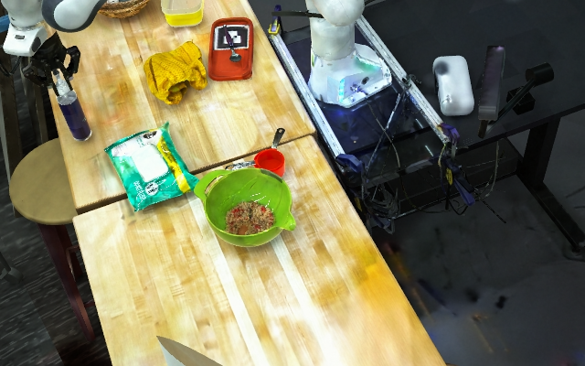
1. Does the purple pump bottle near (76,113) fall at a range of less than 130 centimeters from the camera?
no
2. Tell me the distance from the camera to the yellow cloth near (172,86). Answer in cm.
Somewhere near 202 centimeters.
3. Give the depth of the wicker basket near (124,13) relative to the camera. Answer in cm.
218 centimeters or so.
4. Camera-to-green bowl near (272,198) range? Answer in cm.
Close to 175 centimeters.
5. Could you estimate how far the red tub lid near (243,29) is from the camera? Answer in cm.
216 centimeters.
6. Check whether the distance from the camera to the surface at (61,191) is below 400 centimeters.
yes
